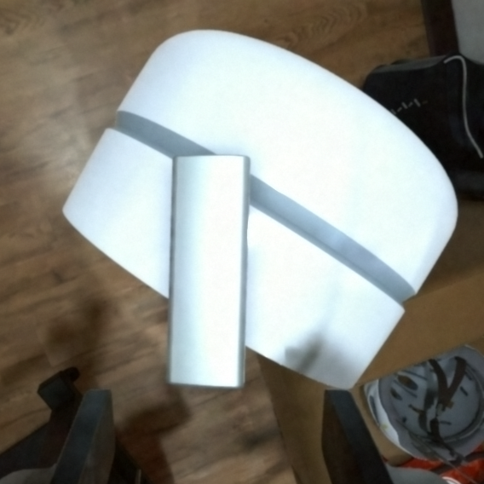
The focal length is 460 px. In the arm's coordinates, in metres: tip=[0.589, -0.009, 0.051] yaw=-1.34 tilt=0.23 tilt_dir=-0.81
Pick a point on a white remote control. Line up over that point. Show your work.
White remote control: pixel (205, 239)
Where the gripper would land: (191, 344)
Error right in the picture ≈ 0.006 m
Error up in the picture ≈ 0.041 m
Picture right, in the arm's axes = (cos(yaw), sin(yaw)) = (cos(-1.34), sin(-1.34)) = (0.229, -0.973)
Picture up, in the arm's axes = (-sin(yaw), cos(yaw)) = (0.973, 0.229)
Move = error right × picture right + error up × picture up = 0.006 × (0.229, -0.973) + 0.041 × (0.973, 0.229) = (0.041, 0.004) m
Target = tip + move = (0.589, -0.009) + (0.041, 0.004) = (0.630, -0.005) m
Distance to move = √(0.041² + 0.004²) = 0.041 m
Lined up already (within 0.02 m)? 0.041 ≥ 0.02, so no
